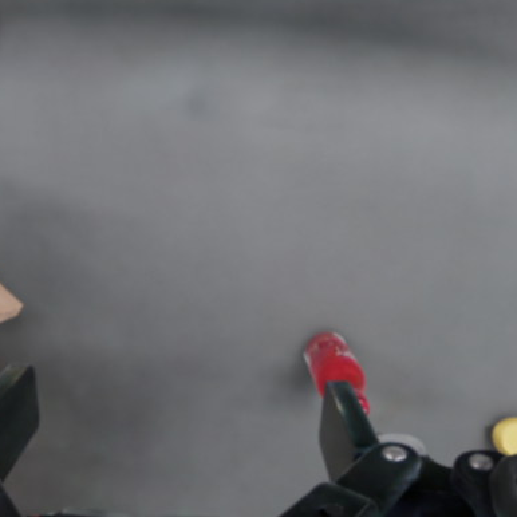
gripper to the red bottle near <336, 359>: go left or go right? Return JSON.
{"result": "right"}

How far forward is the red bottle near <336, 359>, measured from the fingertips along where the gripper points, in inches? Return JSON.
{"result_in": 13}

